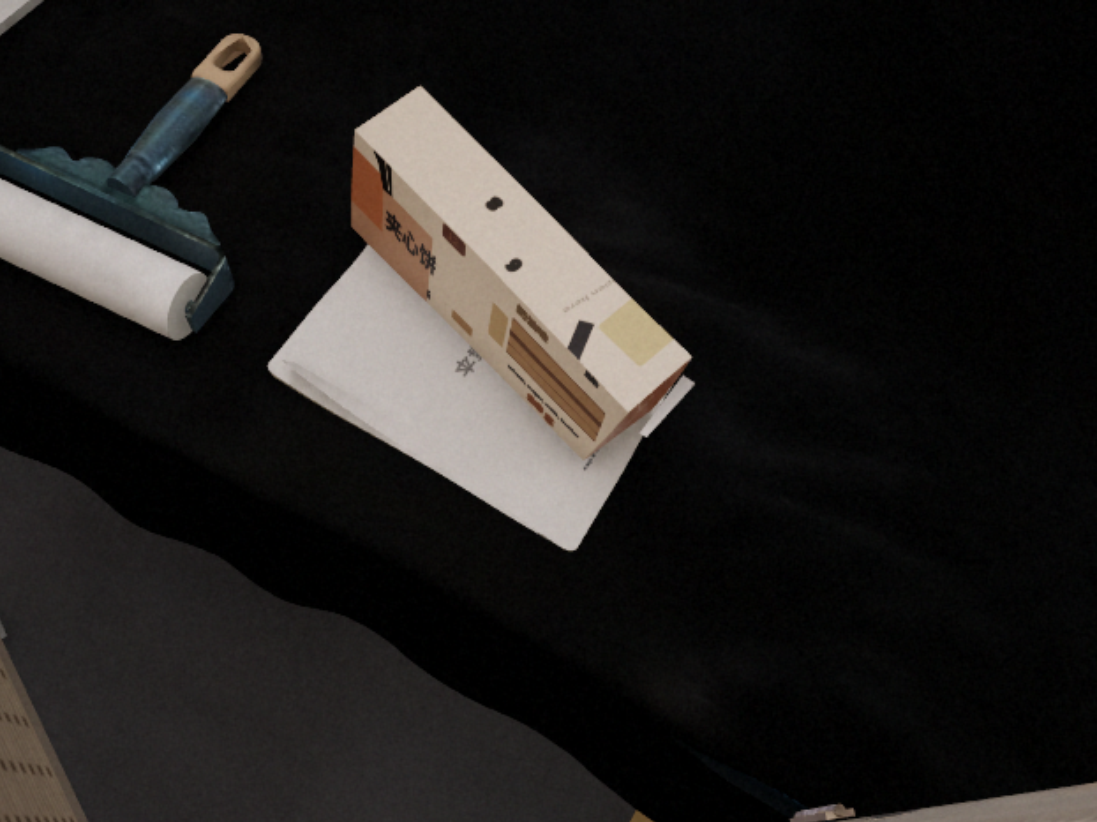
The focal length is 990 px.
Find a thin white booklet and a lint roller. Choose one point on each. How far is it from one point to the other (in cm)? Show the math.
Thin white booklet: pixel (422, 369), depth ≈ 58.6 cm
Lint roller: pixel (71, 265), depth ≈ 55.7 cm
Gap across the image ≈ 20.2 cm
Depth gap = 58.6 − 55.7 = 2.9 cm
Straight-line distance = √(gap across the image² + depth gap²) = √(20.2² + 2.9²) = 20.4 cm
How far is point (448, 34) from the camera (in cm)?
67.9
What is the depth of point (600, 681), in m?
0.533
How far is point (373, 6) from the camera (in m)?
0.683
